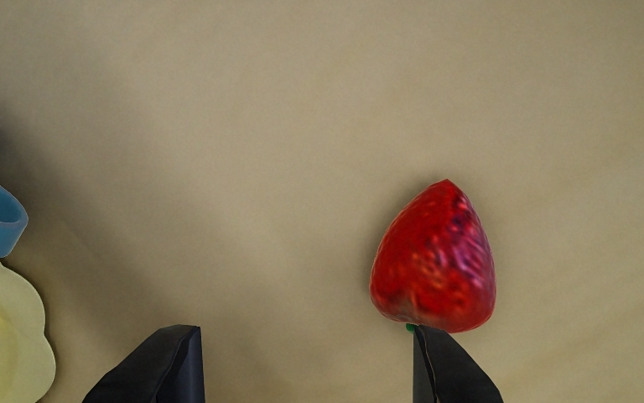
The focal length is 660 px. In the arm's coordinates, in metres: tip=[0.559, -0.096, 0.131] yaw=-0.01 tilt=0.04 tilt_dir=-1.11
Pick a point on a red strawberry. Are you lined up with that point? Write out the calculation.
Red strawberry: pixel (457, 295)
Where the gripper would land: (304, 269)
Offset right in the picture ≈ 0.045 m
Offset up in the picture ≈ 0.007 m (measured in the arm's xy plane; from this camera angle, the point appears below the landing spot)
Picture right, in the arm's axes = (cos(yaw), sin(yaw)) = (cos(-0.01), sin(-0.01)) = (1.000, -0.010)
Picture up, in the arm's axes = (-sin(yaw), cos(yaw)) = (0.010, 1.000)
Move = offset right · picture right + offset up · picture up = 0.045 · (1.000, -0.010) + 0.007 · (0.010, 1.000) = (0.045, 0.007) m
Goal = tip + move = (0.559, -0.096) + (0.045, 0.007) = (0.604, -0.089) m
Length of the move = √(0.045² + 0.007²) = 0.046 m
Lined up (within 0.02 m)? 0.046 ≥ 0.02, so no
